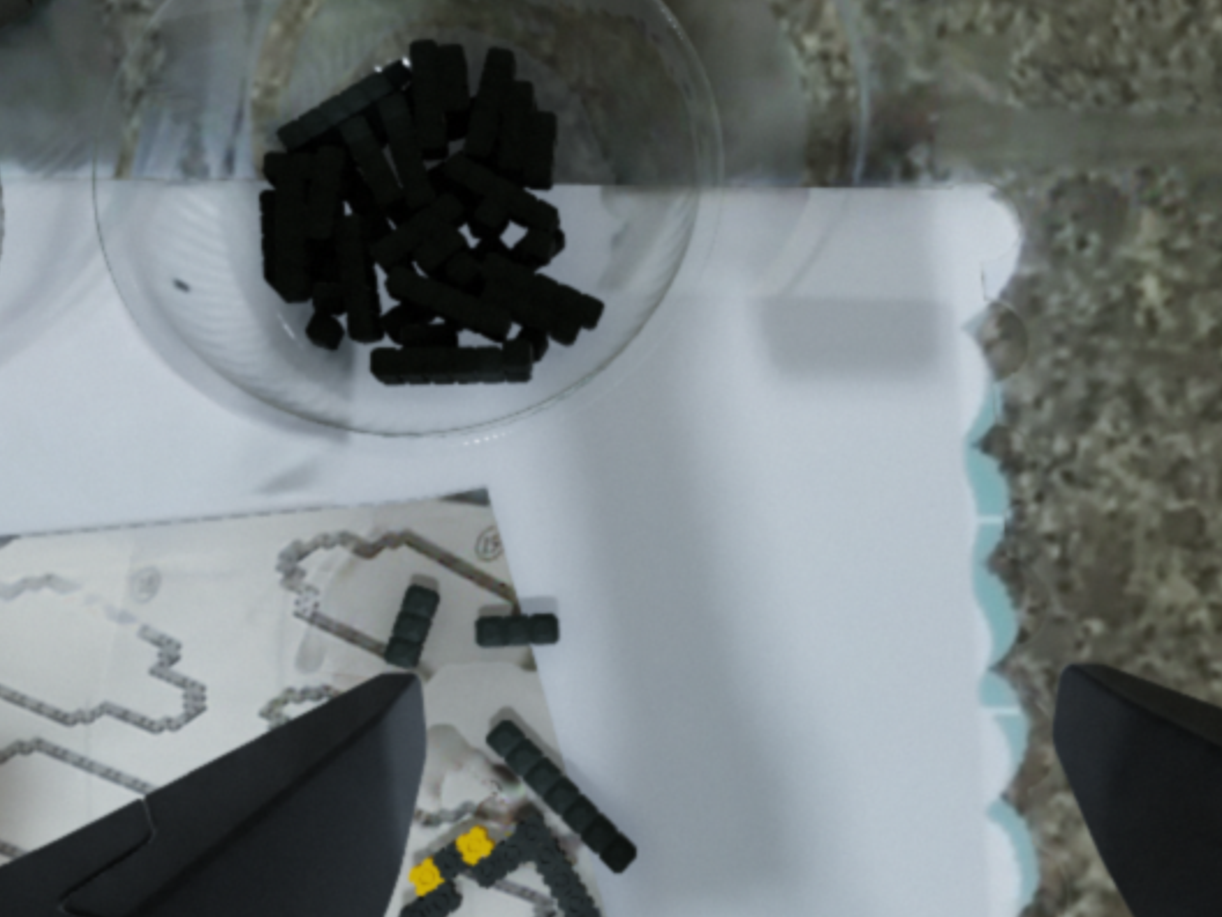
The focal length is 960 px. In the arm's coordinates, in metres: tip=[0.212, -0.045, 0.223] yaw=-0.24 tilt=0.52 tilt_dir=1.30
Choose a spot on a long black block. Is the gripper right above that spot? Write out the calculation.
Long black block: at (445, 209)
Where the gripper would land: (676, 713)
Error right in the image ≈ -0.068 m
Error up in the image ≈ 0.149 m
Image right, in the arm's axes = (cos(yaw), sin(yaw)) = (cos(-0.24), sin(-0.24)) = (0.971, -0.238)
Image up, in the arm's axes = (-sin(yaw), cos(yaw)) = (0.238, 0.971)
Move = error right × image right + error up × image up = -0.068 × (0.971, -0.238) + 0.149 × (0.238, 0.971) = (-0.031, 0.161) m
New position = tip + move = (0.212, -0.045) + (-0.031, 0.161) = (0.181, 0.116) m
Length of the move = √((-0.031)² + 0.161²) = 0.164 m
Lined up (within 0.02 m)? 0.164 ≥ 0.02, so no
